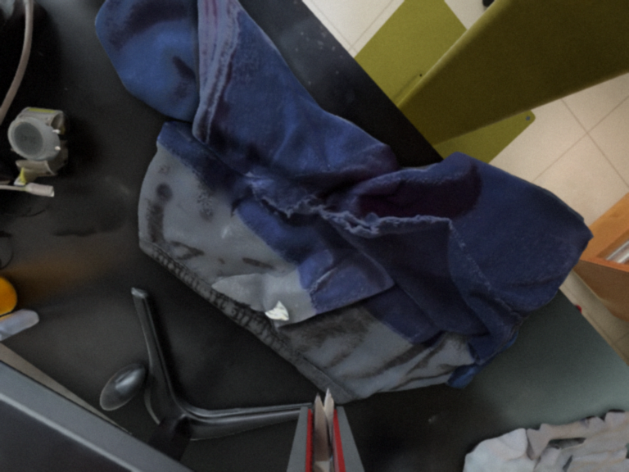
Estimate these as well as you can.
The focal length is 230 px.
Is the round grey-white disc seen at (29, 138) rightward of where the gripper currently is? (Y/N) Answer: N.
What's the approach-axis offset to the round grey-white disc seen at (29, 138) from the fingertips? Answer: Approx. 0.044 m.
